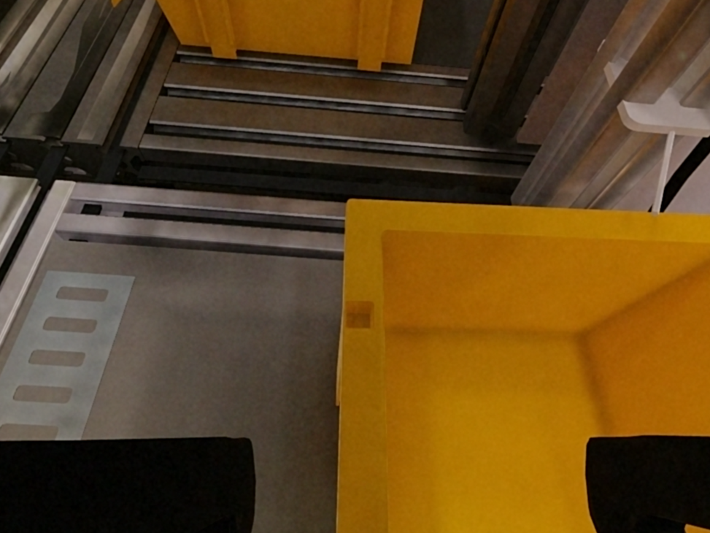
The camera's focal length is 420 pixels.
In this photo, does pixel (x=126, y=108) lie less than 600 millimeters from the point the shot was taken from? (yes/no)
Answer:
yes
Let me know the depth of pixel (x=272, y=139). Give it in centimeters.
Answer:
~24.3 centimeters
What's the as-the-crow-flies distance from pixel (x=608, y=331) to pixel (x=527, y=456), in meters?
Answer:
~0.059 meters
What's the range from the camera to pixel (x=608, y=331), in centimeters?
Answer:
~17.0 centimeters
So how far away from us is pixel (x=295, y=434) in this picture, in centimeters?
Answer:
~16.3 centimeters
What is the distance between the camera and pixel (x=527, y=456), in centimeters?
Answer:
~16.0 centimeters
